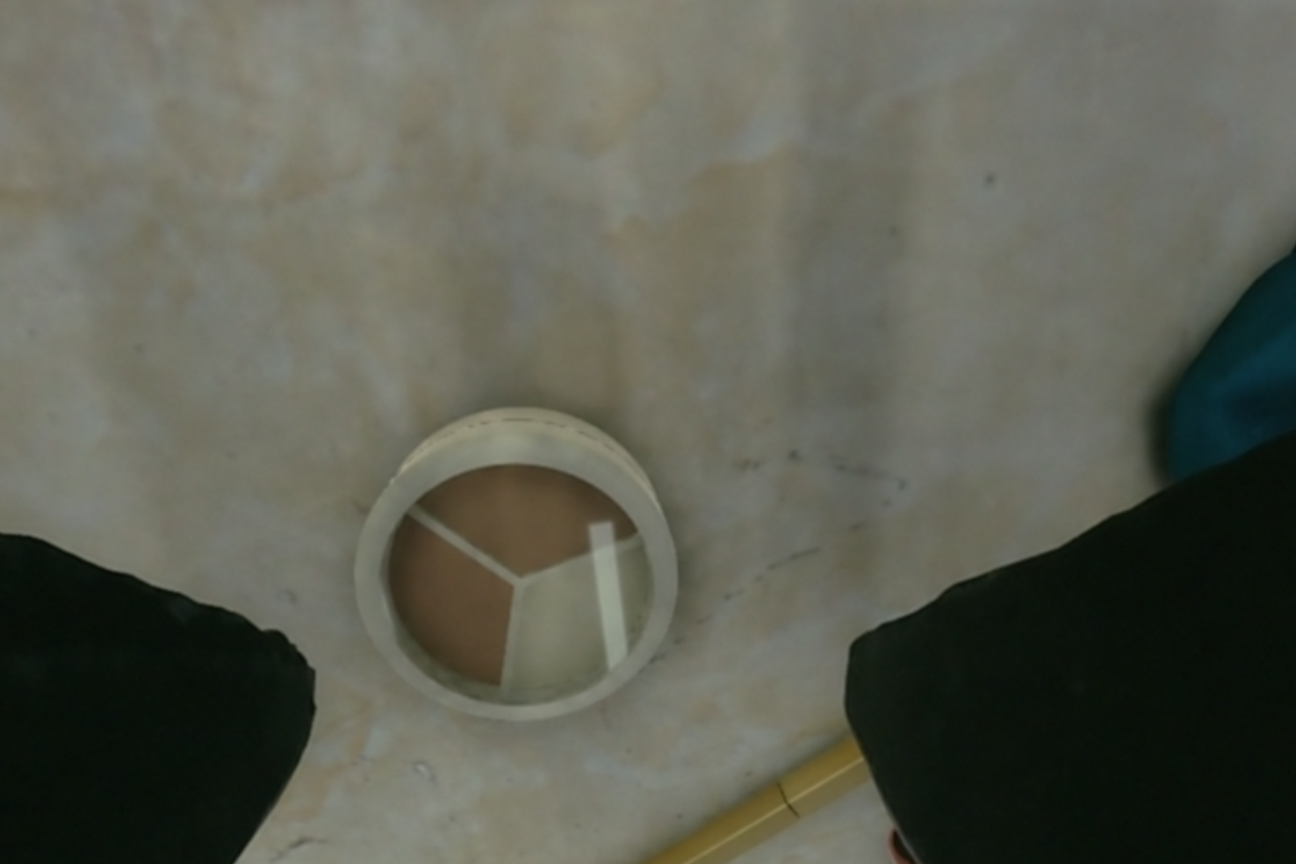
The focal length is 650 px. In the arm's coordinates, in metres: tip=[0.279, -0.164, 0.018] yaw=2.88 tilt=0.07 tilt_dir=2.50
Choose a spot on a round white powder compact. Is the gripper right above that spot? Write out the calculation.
Round white powder compact: pixel (626, 456)
Going straight down, the gripper lands at: (573, 572)
Error right in the image ≈ 0.008 m
Error up in the image ≈ 0.015 m
Image right, in the arm's axes = (cos(yaw), sin(yaw)) = (cos(2.88), sin(2.88)) = (-0.966, 0.259)
Image up, in the arm's axes = (-sin(yaw), cos(yaw)) = (-0.259, -0.966)
Move = error right * image right + error up * image up = 0.008 * (-0.966, 0.259) + 0.015 * (-0.259, -0.966) = (-0.012, -0.012) m
Goal = tip + move = (0.279, -0.164) + (-0.012, -0.012) = (0.267, -0.176) m
Distance to move = sqrt((-0.012)^2 + (-0.012)^2) = 0.017 m
Lined up (within 0.02 m)? 0.017 < 0.02, so yes
